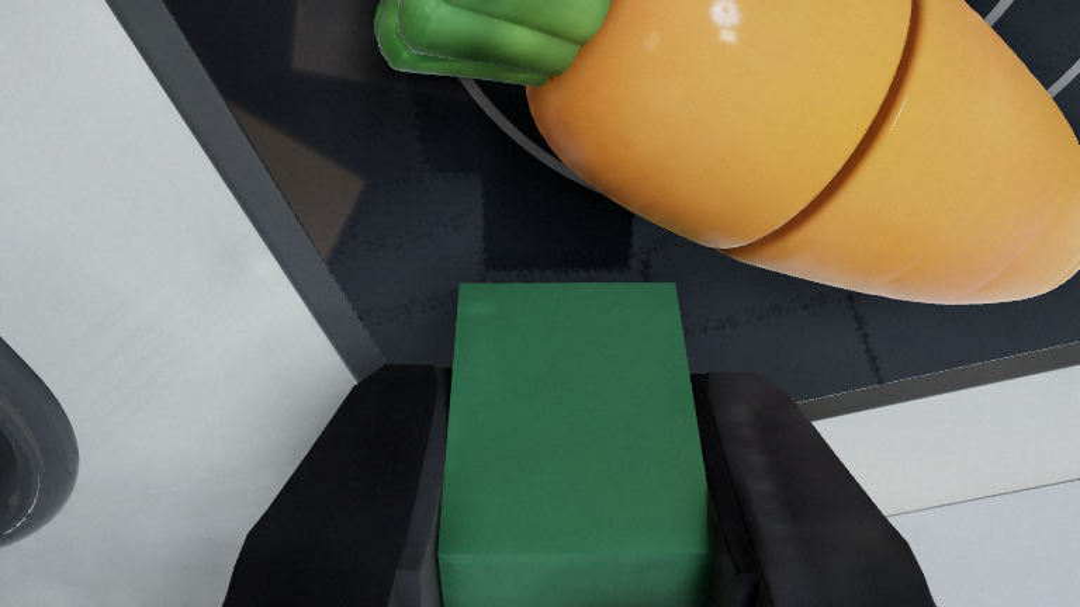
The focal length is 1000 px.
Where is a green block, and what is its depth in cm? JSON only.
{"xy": [553, 457], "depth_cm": 10.1}
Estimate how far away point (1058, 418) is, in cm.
17.9
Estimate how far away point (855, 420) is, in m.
0.179
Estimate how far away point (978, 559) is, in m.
0.186
